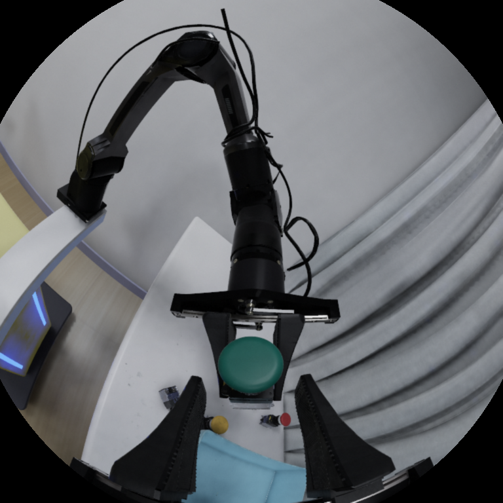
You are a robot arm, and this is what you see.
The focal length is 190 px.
Report the distance the point at [256, 460] lies ahead of the fingertips along the gripper's heading.
=> 1.1 centimeters
Sideways, where's the point at [274, 236] compared to the fingertips?
=> 2.6 centimeters right
how far is the point at [388, 415] away from the gripper tips
=> 38.0 centimeters
How far does the arm still need to advance before the fingertips are even with the point at [274, 236]?
=> 14.2 centimeters
Give me the in-plane correction for aiming the gripper at the point at [256, 460].
=> 1.1 centimeters right, 38.9 centimeters down
